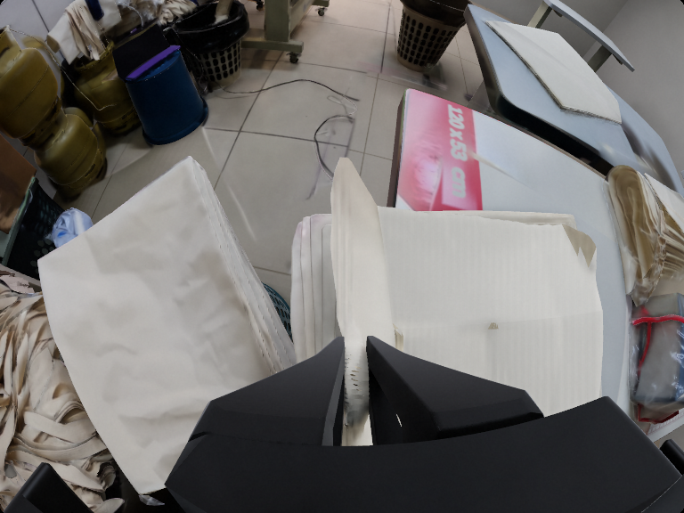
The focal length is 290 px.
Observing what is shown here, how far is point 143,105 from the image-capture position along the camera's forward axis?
0.930 metres

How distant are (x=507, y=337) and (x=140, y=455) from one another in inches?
19.52

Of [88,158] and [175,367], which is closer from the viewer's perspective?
[175,367]

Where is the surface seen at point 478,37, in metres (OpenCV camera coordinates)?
(0.355, -0.568, 0.554)

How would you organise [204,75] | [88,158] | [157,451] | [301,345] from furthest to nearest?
[204,75], [88,158], [157,451], [301,345]

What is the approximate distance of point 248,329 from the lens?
345 mm

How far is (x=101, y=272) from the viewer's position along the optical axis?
33.5cm

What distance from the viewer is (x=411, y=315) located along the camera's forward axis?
215mm

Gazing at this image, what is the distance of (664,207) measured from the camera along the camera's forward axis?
10.79 inches

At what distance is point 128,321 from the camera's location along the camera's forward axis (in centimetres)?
32.9

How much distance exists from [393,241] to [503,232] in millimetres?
131

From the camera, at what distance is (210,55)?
106.1cm

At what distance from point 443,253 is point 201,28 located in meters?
1.687

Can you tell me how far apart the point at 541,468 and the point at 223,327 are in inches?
14.55

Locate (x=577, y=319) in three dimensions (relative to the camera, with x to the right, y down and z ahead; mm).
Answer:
(267, 71, 251)

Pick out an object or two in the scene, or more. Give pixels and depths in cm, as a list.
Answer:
- cream fabric strip (78,431): 27.9 cm
- olive gas cylinder (74,158): 85.5 cm

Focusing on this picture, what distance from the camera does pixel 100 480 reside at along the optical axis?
264 millimetres

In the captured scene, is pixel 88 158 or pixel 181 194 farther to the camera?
pixel 88 158
